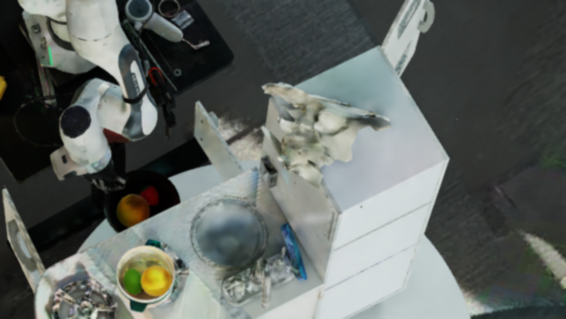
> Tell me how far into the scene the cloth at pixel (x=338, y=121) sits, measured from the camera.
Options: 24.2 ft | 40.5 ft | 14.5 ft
14.5 ft
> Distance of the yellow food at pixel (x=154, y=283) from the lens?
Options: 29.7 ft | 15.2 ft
15.2 ft
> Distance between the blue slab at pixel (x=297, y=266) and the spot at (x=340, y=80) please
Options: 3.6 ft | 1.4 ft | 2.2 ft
1.4 ft
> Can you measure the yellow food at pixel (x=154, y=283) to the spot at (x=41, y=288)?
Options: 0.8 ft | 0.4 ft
0.8 ft
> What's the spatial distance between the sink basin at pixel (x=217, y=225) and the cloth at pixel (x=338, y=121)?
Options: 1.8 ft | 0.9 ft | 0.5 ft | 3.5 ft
1.8 ft
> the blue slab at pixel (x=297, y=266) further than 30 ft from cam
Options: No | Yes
No
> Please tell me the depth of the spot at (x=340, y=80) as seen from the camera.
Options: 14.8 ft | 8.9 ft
14.8 ft
